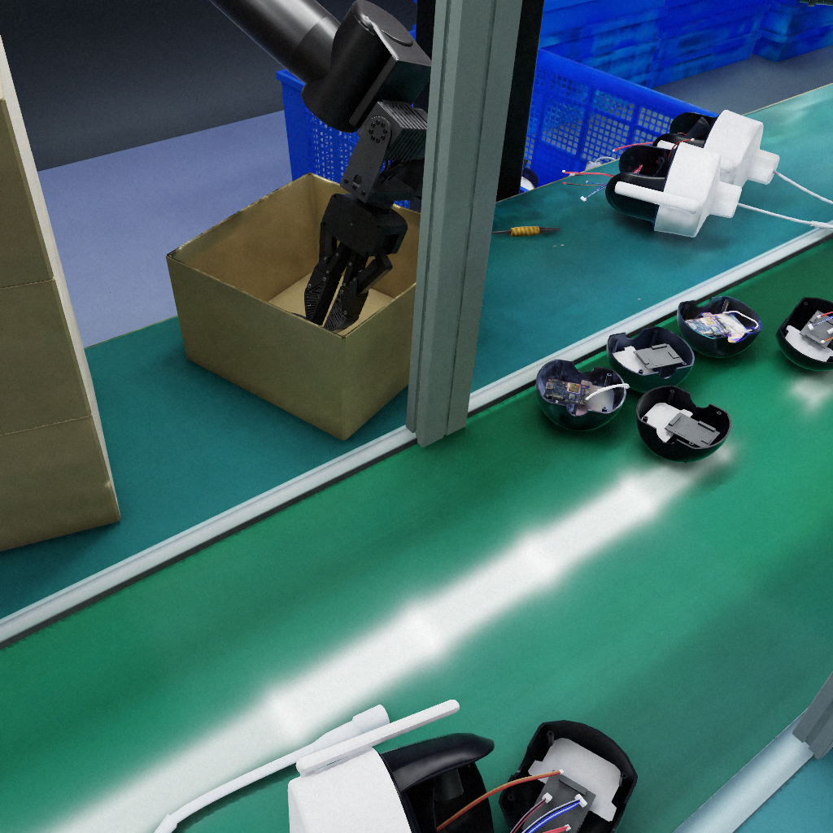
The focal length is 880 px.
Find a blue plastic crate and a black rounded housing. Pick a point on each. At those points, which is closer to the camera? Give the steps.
Blue plastic crate: pixel (549, 165), depth ≈ 256.4 cm
Black rounded housing: pixel (704, 434), depth ≈ 105.6 cm
Compare the depths: 105.6 < 256.4
Closer to the camera: black rounded housing
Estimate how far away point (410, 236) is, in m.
1.194
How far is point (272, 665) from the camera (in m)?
0.836
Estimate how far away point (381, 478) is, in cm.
102.3
